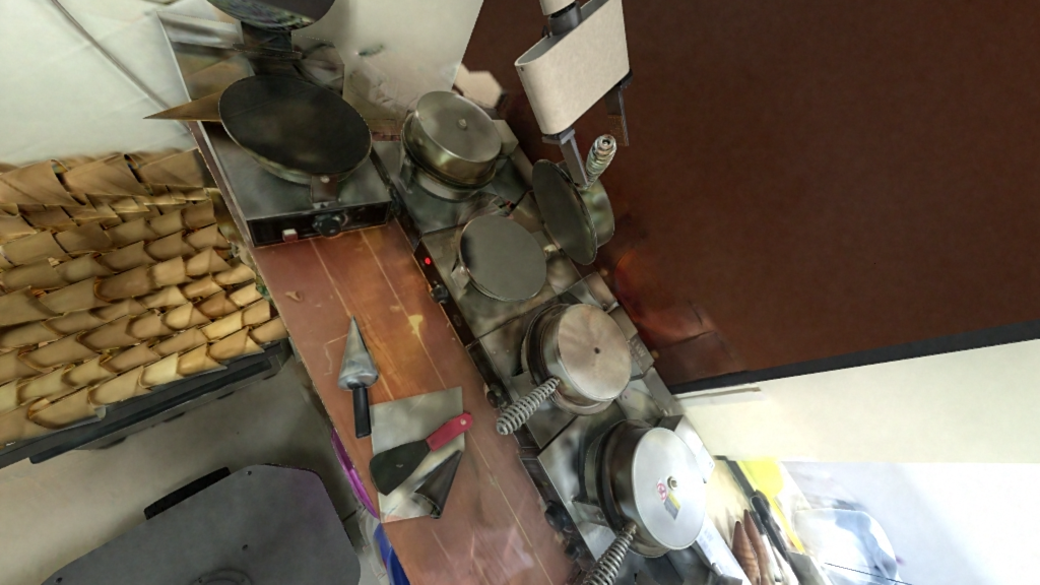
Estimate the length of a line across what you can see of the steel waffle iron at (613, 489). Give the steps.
True span ≈ 33.6 cm
Edge pixels: (552, 528), (698, 437)
Span in the image = √((698 − 552)² + (528 − 437)²) = 172 px
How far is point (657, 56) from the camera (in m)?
0.544
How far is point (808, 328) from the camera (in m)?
0.524
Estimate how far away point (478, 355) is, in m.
0.662
